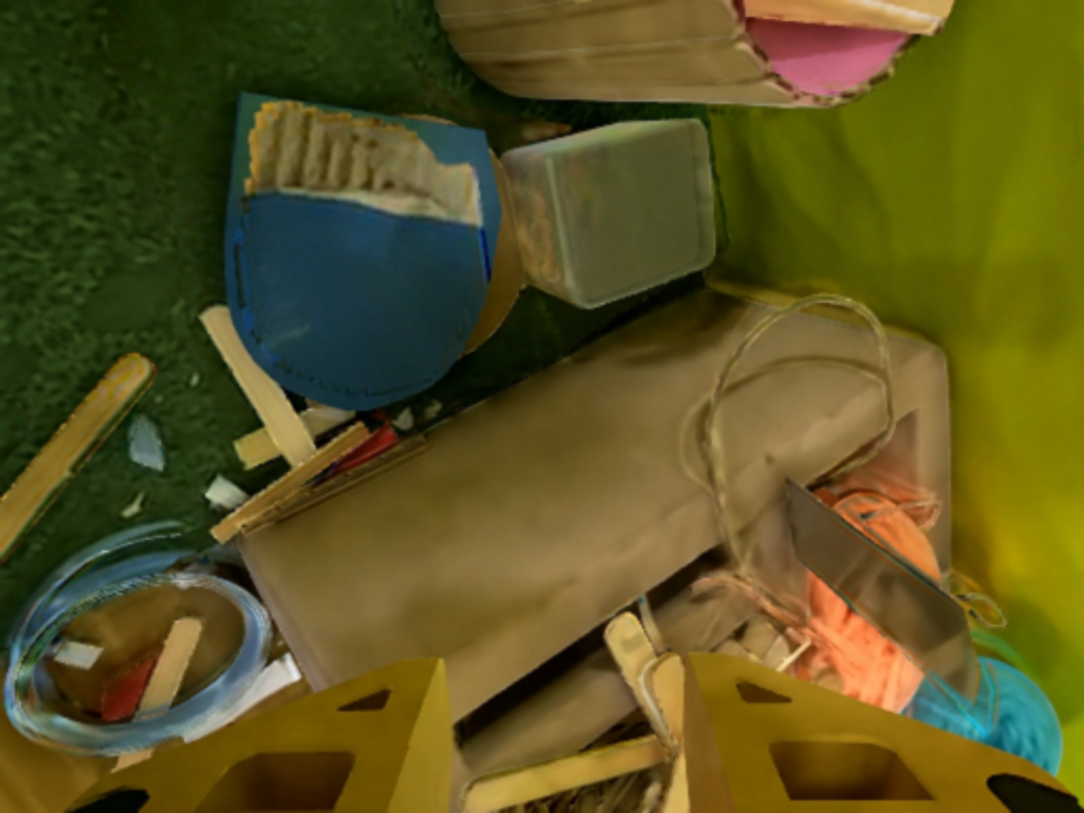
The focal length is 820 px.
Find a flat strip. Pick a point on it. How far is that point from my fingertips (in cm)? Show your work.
Where the fingertips would meet: pixel (565, 681), depth ≈ 9.5 cm
Flat strip: pixel (936, 623), depth ≈ 22.6 cm
Ahead = object depth - fingertip depth = 22.6 - 9.5 = 13.1 cm
Right of the fingertips ≈ 10.6 cm
Down from the fingertips ≈ 2.8 cm
Straight-line distance = √(ahead² + right² + down²) = √(13.1² + 10.6² + 2.8²) = 17.1 cm
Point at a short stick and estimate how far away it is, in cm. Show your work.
Pixel: (257, 384)
Edges: (210, 305), (304, 459)
Span in pixels = √((304 - 210)² + (459 - 305)²) = 180 px
True span ≈ 5.0 cm
Distance = focal length · true span / span in pixels = 820 · 5.0 / 180 = 22.8 cm
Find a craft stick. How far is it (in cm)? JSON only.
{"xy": [98, 405], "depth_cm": 20.4}
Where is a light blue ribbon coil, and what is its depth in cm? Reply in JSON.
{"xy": [22, 674], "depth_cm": 21.1}
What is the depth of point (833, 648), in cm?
23.7
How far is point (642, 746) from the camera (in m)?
0.213
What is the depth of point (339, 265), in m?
0.222
